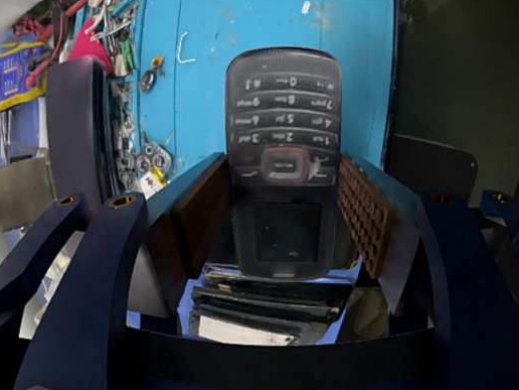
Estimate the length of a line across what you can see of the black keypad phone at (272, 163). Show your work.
True size ≈ 4.3 cm
Opposite edges: (227, 163), (339, 163)
Size in pixels = 339 - 227 = 112 px
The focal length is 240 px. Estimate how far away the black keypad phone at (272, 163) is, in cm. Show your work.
Distance from the camera = focal length · true size / size in pixels = 240 · 4.3 / 112 = 9.2 cm
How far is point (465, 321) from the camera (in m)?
0.015
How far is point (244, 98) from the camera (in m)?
0.081
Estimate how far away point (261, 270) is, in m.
0.110
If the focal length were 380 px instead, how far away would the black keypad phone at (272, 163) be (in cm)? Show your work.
Distance from the camera = focal length · true size / size in pixels = 380 · 4.3 / 112 = 14.6 cm
